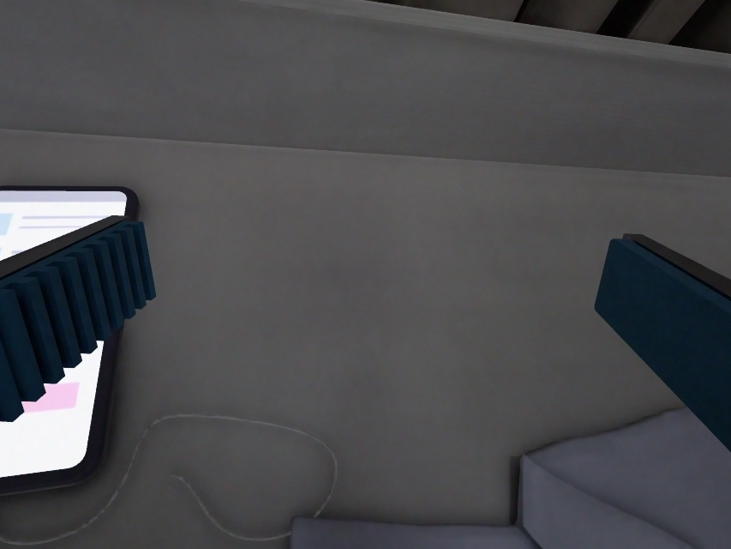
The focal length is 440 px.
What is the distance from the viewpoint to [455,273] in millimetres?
269

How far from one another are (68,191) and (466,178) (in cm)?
24.7

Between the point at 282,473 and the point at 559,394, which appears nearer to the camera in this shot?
the point at 282,473

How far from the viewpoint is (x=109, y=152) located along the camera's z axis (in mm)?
275

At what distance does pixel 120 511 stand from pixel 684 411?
275mm

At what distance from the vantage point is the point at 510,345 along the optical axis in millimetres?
248

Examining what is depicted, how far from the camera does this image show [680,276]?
0.217 ft

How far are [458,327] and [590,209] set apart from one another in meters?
0.157

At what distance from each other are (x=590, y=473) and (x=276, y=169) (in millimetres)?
247

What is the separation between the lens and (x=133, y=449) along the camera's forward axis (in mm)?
189

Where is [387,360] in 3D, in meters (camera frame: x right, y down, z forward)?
(0.012, 0.045, 0.231)

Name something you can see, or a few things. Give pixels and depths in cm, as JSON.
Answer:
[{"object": "white cable", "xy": [322, 443], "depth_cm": 20.1}]

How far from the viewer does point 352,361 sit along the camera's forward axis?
0.745 ft

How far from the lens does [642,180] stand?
354mm

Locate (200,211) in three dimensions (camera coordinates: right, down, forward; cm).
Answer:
(-9.7, -3.7, 26.2)

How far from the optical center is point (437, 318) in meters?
0.250

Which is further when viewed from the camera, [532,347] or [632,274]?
[532,347]

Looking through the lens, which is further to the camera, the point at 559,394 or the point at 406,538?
the point at 559,394
